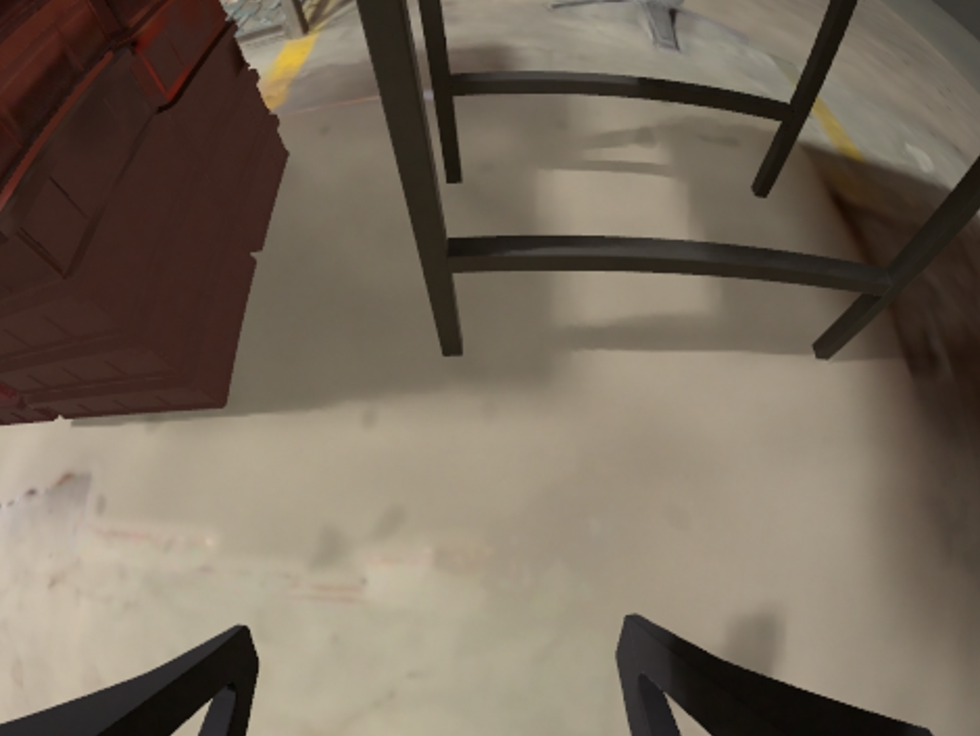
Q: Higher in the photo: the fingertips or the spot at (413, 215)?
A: the spot at (413, 215)
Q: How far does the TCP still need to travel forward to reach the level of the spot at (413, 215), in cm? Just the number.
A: 39.9
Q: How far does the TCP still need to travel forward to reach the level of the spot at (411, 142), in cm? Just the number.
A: 32.7
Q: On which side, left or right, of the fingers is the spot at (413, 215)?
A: left
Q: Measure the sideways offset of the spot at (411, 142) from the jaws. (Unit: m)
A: left 0.025
